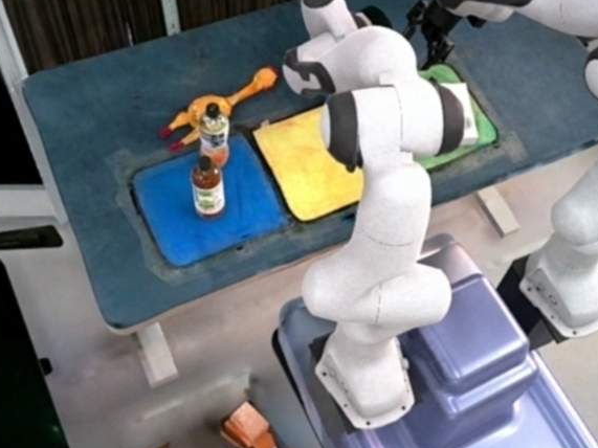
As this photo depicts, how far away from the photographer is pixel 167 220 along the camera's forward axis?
70.20 inches

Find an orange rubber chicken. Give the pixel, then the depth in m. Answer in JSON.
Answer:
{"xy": [270, 73], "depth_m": 1.950}

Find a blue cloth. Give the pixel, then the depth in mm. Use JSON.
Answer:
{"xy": [179, 246], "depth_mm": 1753}

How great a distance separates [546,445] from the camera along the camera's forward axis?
1.924m

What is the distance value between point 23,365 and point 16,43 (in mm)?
773

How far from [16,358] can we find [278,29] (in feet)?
3.458

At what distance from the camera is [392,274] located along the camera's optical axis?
4.022ft

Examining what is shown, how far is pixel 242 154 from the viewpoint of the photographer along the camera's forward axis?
187.8 centimetres

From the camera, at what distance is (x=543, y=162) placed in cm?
192.1

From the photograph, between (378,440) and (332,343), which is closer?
(332,343)

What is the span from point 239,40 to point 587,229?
106.6cm

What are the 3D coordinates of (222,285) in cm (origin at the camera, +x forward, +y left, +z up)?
(171.5, 16.5, -13.3)

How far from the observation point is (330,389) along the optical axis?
1600mm

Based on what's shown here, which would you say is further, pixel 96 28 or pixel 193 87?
pixel 96 28

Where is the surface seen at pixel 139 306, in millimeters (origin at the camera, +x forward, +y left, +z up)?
(1685, 337, -174)

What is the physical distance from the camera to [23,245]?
1849mm

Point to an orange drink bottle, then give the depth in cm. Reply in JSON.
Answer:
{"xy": [219, 154], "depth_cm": 179.6}

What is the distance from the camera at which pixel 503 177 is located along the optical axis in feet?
6.210

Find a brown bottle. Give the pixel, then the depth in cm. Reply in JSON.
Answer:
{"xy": [204, 186], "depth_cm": 166.5}

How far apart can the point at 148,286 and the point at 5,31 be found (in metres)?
0.699

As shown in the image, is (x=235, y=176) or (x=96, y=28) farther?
(x=96, y=28)
